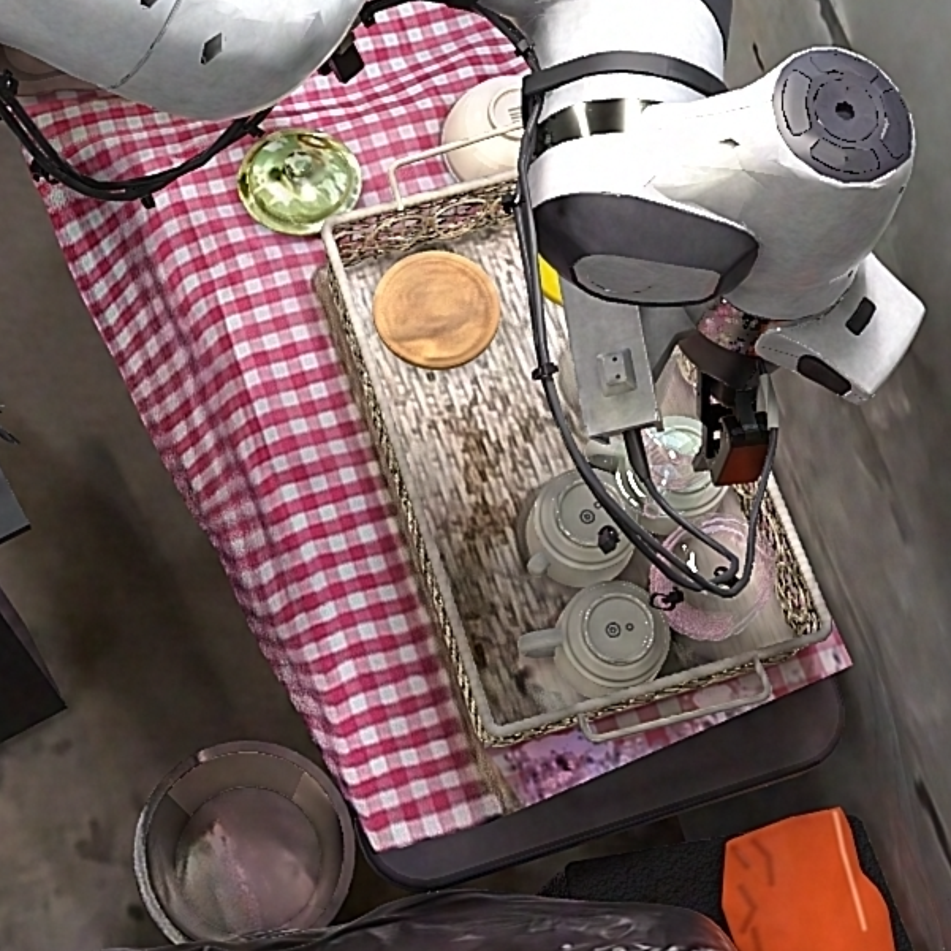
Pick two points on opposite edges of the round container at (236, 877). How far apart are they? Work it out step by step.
Actual size ≈ 21.2 cm
Opposite edges: (133, 853), (352, 824)
Size in pixels = √((352 − 133)² + (853 − 824)²) = 221 px
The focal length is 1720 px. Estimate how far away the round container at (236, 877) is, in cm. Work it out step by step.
Depth = focal length × actual size ÷ size in pixels = 1720 × 21.2 ÷ 221 = 165.0 cm
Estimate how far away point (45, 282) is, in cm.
214.0
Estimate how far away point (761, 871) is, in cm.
125.8
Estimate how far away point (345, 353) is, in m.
1.323
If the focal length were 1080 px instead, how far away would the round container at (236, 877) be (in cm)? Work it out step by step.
Depth = focal length × actual size ÷ size in pixels = 1080 × 21.2 ÷ 221 = 103.6 cm
